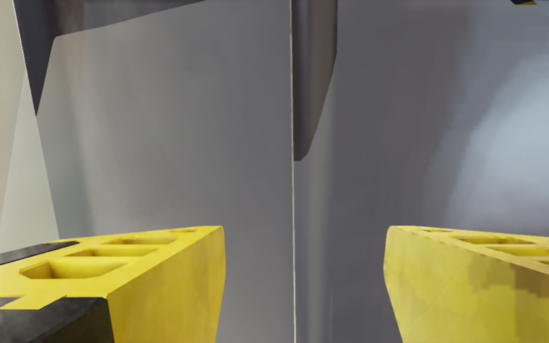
- Point (31, 76) is the target. How far do I shift sideways and vertically to align? Use inches.
= 8.1 left; 0.6 up
- What up/down adjustment of the end effector, in its own frame, centers it on point (47, 25)? Use inches.
= 2.1 up
- Point (47, 25): left or right of the hand?
= left
- How far forward along the gripper's axis does point (47, 25) sit relative to the gripper's fingertips? Use inches. Just the number.
= 9.9
- In the end effector's frame, what displacement reaches point (15, 77)? Use inches.
= 9.7 left; 0.4 up; 11.3 forward
- How far forward along the gripper's axis does point (31, 76) sit relative to the gripper's fingertips? Use inches. Just the number.
= 9.6
